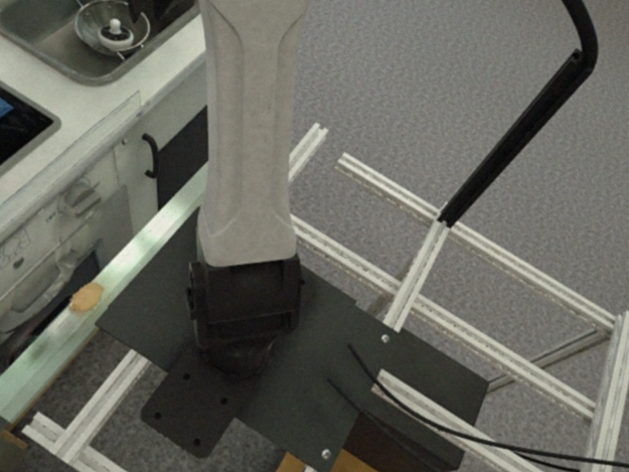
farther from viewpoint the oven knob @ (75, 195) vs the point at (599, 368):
point at (599, 368)
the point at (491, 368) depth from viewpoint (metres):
1.28
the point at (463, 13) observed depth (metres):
1.97
